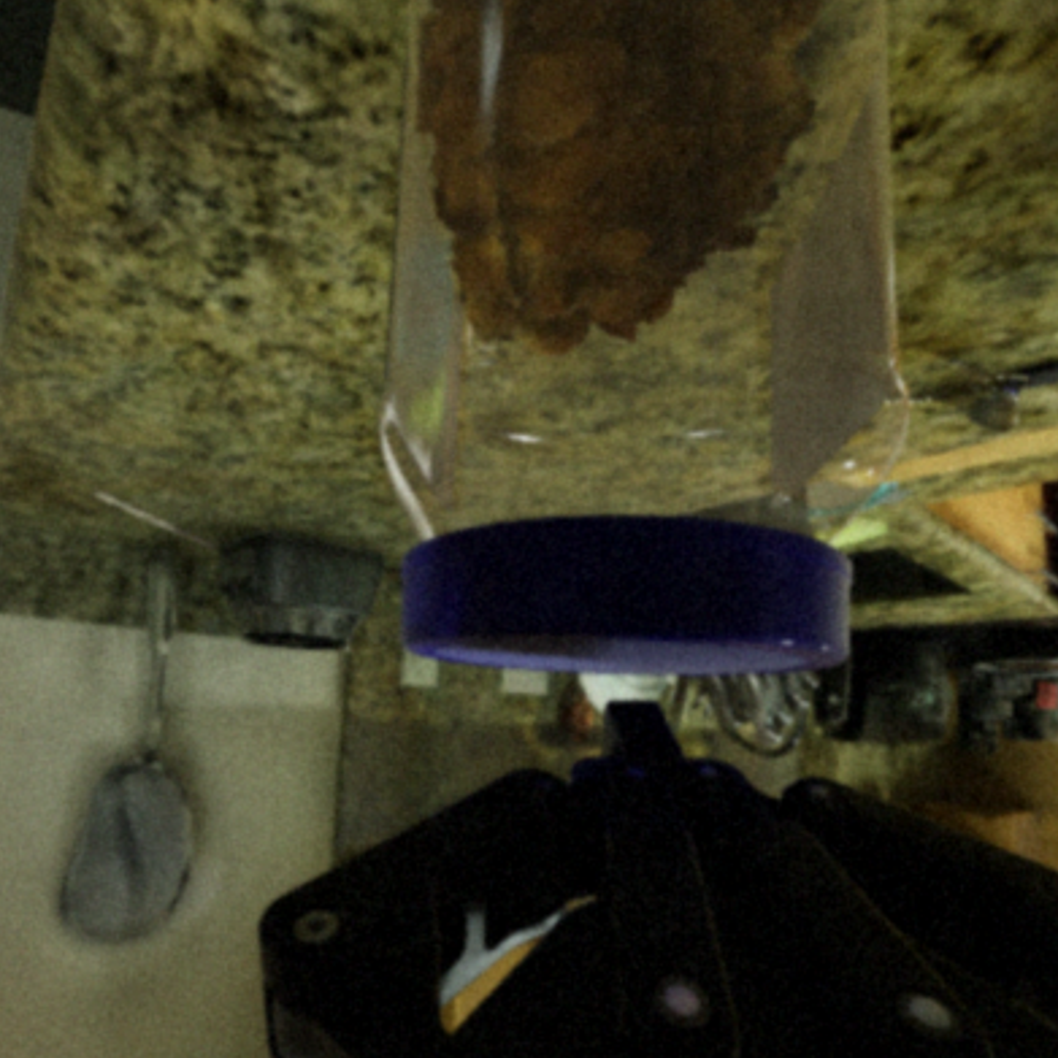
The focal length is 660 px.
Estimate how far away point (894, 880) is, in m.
0.115
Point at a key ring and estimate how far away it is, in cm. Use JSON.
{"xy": [986, 415], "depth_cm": 37.8}
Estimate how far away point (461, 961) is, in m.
0.104
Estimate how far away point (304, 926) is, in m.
0.082
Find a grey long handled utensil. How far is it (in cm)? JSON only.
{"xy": [104, 902], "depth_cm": 78.7}
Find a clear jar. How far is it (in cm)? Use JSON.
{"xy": [599, 39], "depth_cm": 13.4}
